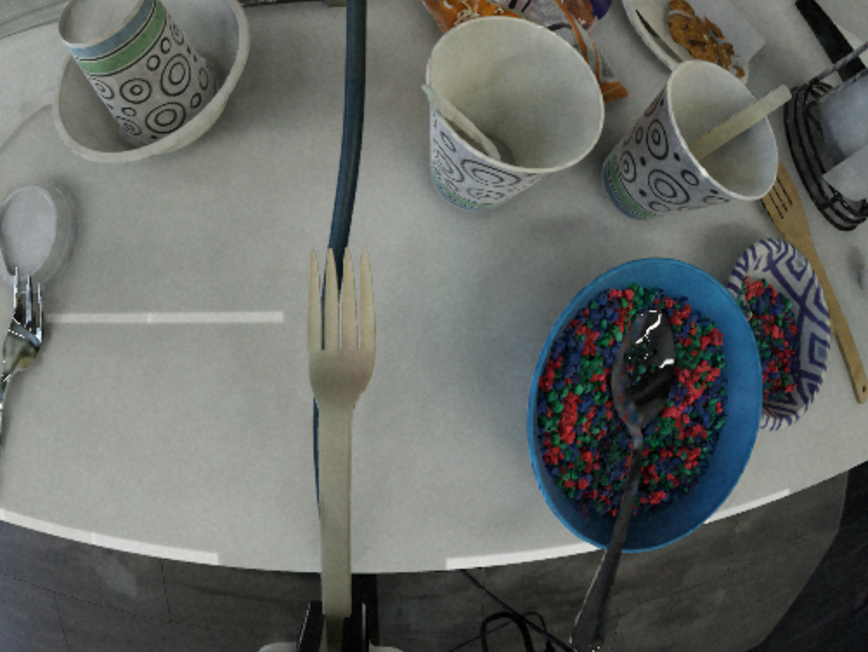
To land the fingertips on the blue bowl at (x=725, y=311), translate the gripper 24.0 cm right, 12.2 cm up and 8.4 cm forward.
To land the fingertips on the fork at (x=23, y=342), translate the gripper 26.2 cm left, 10.3 cm up and 14.0 cm forward.
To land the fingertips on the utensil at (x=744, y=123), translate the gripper 24.0 cm right, 23.1 cm up and 3.5 cm forward.
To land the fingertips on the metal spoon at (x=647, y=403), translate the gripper 19.1 cm right, 6.5 cm up and 11.2 cm forward.
